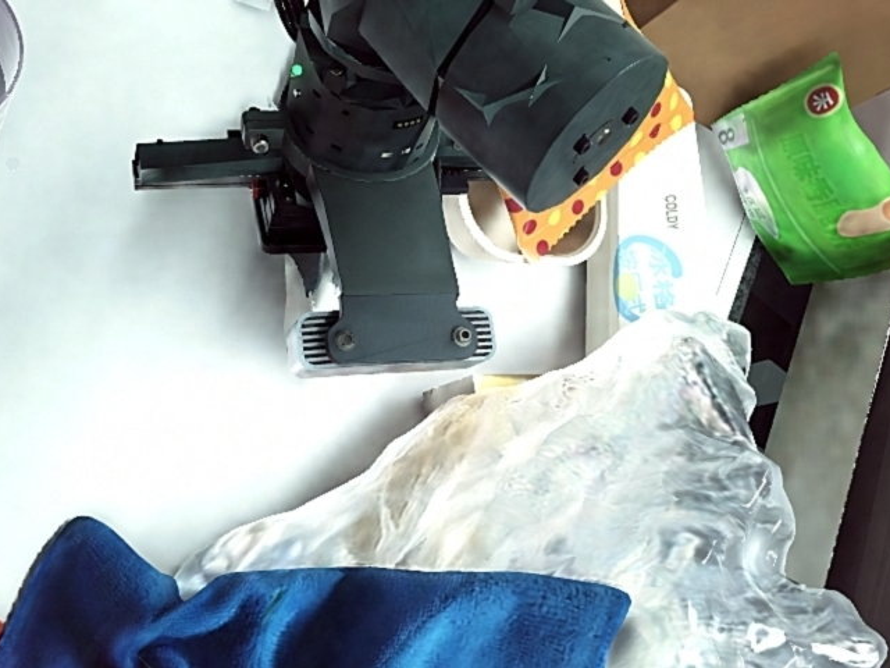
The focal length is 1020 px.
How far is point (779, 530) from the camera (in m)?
0.525
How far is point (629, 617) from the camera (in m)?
0.434
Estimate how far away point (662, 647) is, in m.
0.431
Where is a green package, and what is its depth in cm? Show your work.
Position in the image: (810, 155)
Edges: (753, 226), (880, 156)
Apparent size = √((880 - 753)² + (226 - 156)²) = 145 px
Physical size ≈ 10.7 cm
Distance from the camera = focal length · physical size / apparent size = 1020 · 10.7 / 145 = 75.3 cm
